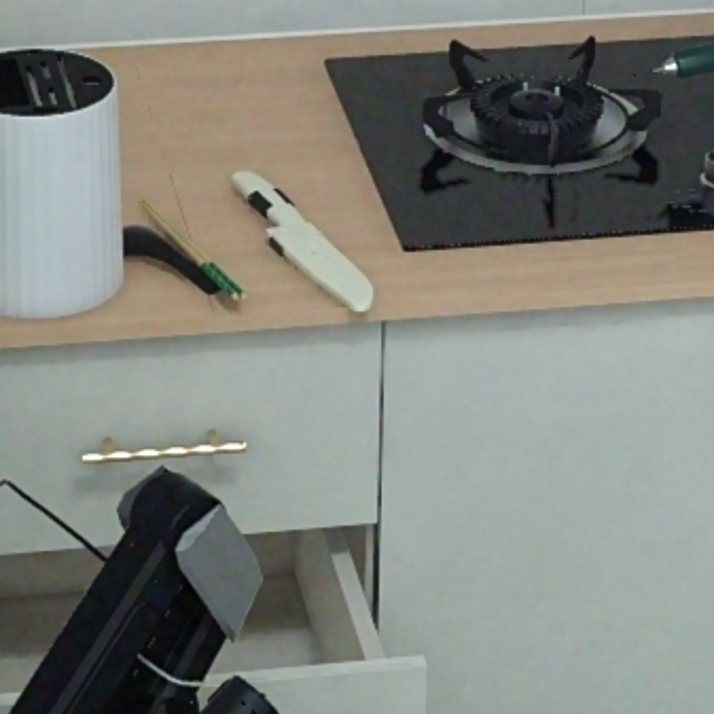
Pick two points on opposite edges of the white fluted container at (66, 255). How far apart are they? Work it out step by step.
True span ≈ 24.1 cm
Edges: (37, 49), (37, 317)
Span in pixels = 317 - 49 = 268 px
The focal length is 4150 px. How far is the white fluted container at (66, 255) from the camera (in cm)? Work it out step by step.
Distance = focal length * true span / span in pixels = 4150 * 24.1 / 268 = 373.2 cm
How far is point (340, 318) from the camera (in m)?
3.725
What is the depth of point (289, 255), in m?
3.790
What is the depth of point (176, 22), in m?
4.218
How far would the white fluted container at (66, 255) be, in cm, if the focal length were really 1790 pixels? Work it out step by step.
Distance = focal length * true span / span in pixels = 1790 * 24.1 / 268 = 161.0 cm
